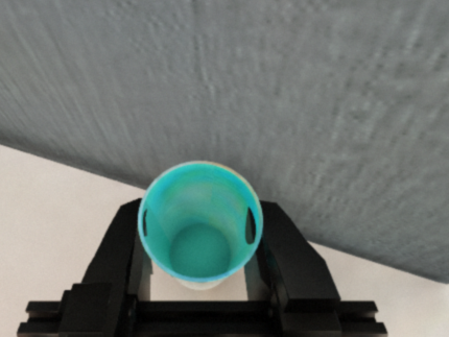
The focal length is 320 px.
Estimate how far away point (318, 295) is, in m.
0.078
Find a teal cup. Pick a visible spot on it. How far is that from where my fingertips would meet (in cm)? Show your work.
Where the fingertips would meet: at (198, 209), depth: about 12.7 cm
Teal cup: at (192, 209), depth: about 14.0 cm
Forward = object depth - fingertip depth = 14.0 - 12.7 = 1.3 cm
Right of the fingertips: about -0.3 cm
Down from the fingertips: about 0.3 cm
Distance = sqrt(forward^2 + right^2 + down^2) = sqrt(1.3^2 + (-0.3)^2 + 0.3^2) = 1.4 cm
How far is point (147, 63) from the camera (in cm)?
11.3
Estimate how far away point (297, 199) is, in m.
0.155
